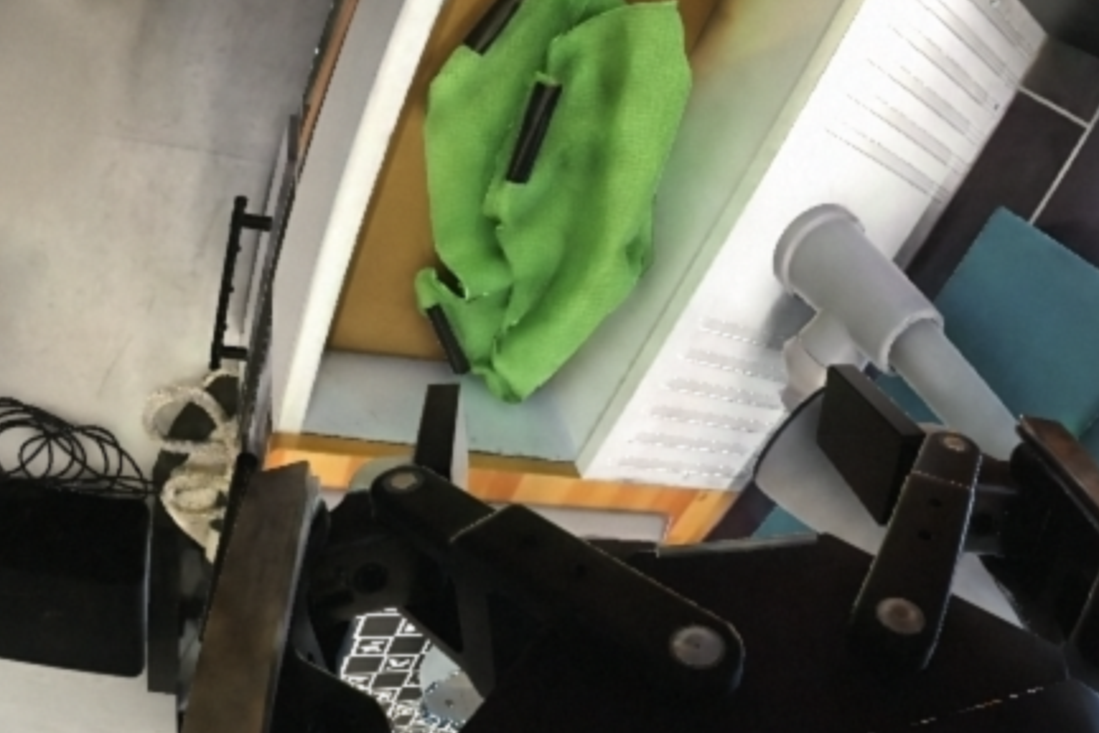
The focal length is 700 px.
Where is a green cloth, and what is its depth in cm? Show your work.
Location: (560, 215)
Edges: (425, 147), (656, 197)
Span in pixels = √((656 − 425)² + (197 − 147)²) = 236 px
Physical span ≈ 10.9 cm
Distance = focal length × physical span / span in pixels = 700 × 10.9 / 236 = 32.3 cm
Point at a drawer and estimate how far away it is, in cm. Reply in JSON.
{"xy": [288, 159], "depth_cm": 58.2}
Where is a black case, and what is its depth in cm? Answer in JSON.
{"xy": [29, 589], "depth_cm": 83.5}
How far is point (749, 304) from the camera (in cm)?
32.3
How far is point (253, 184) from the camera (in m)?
0.75
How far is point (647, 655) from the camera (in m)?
0.07
